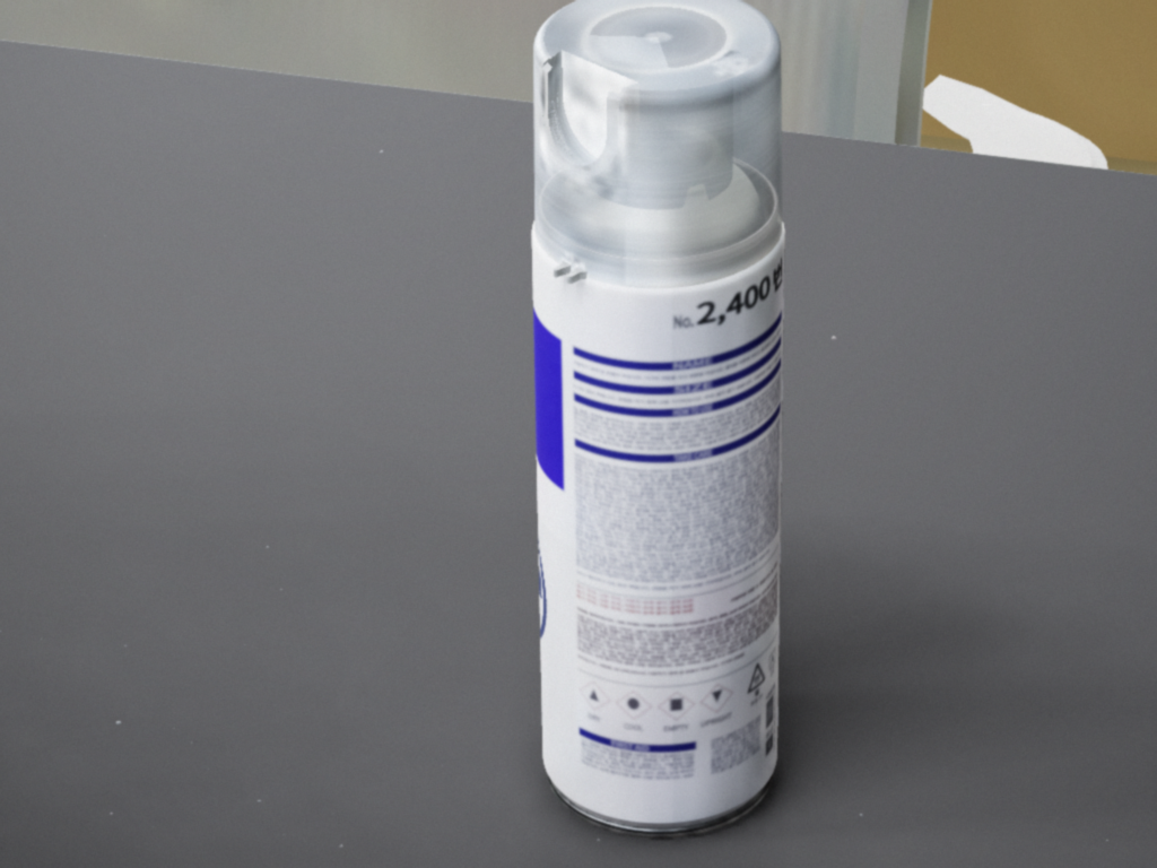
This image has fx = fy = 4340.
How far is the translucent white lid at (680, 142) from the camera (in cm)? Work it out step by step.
Physical span ≈ 5.8 cm
Edges: (534, 144), (781, 142)
Span in pixels = sqrt((781 - 534)^2 + (144 - 142)^2) = 247 px
Distance = focal length * physical span / span in pixels = 4340 * 5.8 / 247 = 101.9 cm
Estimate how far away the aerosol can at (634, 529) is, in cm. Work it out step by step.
Physical span ≈ 6.0 cm
Edges: (537, 529), (780, 531)
Span in pixels = sqrt((780 - 537)^2 + (531 - 529)^2) = 243 px
Distance = focal length * physical span / span in pixels = 4340 * 6.0 / 243 = 107.2 cm
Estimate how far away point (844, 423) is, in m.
1.26
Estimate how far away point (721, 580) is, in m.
1.06
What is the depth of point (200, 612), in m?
1.19
